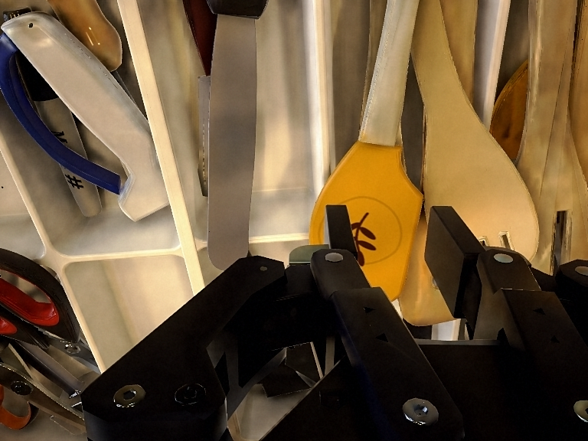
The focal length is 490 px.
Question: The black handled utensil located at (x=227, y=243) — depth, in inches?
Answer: About 12.2 in

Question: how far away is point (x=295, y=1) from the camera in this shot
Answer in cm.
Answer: About 27.9 cm

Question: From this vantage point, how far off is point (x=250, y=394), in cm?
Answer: About 47.4 cm

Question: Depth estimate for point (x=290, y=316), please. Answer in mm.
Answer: About 121 mm

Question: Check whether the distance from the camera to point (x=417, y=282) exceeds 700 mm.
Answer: Nope

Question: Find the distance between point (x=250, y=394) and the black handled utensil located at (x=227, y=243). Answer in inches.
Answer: About 8.9 in

